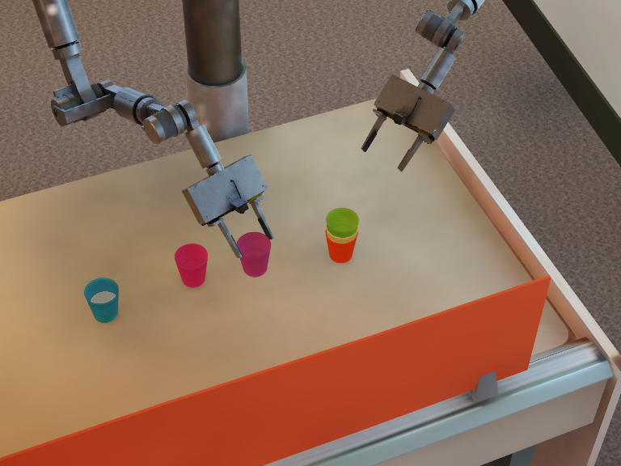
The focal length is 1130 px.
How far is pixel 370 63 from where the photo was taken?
4317 mm

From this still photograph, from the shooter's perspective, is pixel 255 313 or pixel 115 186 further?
pixel 115 186

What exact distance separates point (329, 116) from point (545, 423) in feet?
3.332

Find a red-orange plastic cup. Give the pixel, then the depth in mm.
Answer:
(340,256), 2638 mm

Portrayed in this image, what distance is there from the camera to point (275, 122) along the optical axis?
4089mm

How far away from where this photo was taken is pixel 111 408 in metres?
2.386

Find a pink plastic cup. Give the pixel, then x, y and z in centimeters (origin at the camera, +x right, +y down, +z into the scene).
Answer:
[195,257], at (-26.6, 5.7, 261.6)

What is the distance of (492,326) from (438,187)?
2.337 feet

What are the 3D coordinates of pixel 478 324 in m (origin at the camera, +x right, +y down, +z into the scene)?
(0.319, 0.175, 2.160)

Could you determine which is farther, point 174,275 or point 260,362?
point 174,275

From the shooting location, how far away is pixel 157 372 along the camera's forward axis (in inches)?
96.44

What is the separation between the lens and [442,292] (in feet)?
8.548

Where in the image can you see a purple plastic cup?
(258, 242)

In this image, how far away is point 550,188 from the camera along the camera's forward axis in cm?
387.2

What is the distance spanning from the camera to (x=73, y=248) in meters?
2.688

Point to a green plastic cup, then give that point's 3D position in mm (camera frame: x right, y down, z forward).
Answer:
(348, 224), at (89, -20, 2638)

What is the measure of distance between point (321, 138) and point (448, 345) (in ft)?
3.073

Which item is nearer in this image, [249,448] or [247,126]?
[249,448]

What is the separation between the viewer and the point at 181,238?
106.80 inches

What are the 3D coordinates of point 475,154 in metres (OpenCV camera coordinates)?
(0.581, -0.277, 3.985)

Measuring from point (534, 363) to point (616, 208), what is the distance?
1.544 m

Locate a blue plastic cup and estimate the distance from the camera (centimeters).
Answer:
[102, 287], 253.7 centimeters
